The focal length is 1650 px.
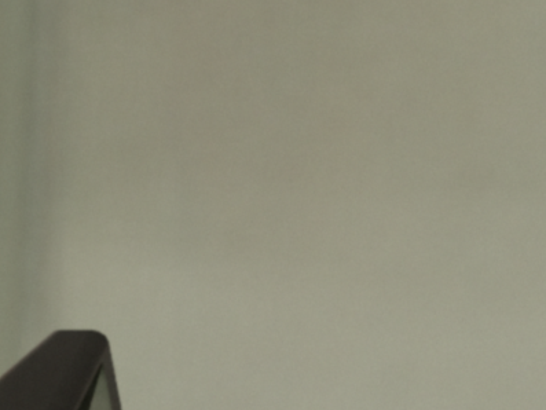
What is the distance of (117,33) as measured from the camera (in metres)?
0.346

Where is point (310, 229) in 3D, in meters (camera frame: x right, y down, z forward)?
(0.007, 0.005, 0.325)

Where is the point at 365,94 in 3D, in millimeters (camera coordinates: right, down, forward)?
(19, -22, 337)

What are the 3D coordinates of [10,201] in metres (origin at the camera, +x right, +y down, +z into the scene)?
(-0.050, -0.001, 0.323)

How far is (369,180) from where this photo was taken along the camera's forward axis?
32.8cm

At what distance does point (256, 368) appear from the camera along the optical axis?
313 mm

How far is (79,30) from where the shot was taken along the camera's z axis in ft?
1.137

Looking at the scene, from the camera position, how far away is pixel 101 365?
99 mm

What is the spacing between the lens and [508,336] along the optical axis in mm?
313

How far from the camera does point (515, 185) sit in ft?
1.070

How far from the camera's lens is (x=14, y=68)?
335 millimetres

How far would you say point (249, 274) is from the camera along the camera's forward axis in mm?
322
